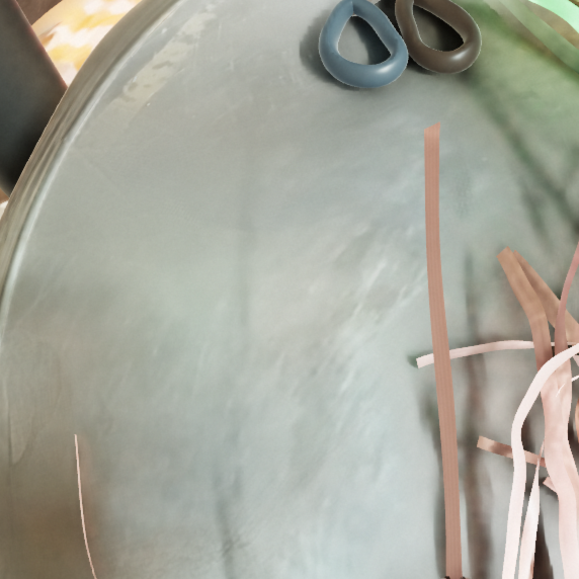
Please report the distance between the lens and point (493, 380). Report lengths in centimeters. -> 21.3 cm.
Let me know the depth of point (298, 228). Report lengths in centimeters. -> 26.6 cm.
Is point (221, 551) farther from the camera than point (50, 384)? -> No.
Is it the case that point (387, 94) is closer to the camera than point (315, 516)? -> No.
Depth to point (138, 388), please. Report lengths in centimeters. -> 24.4 cm.
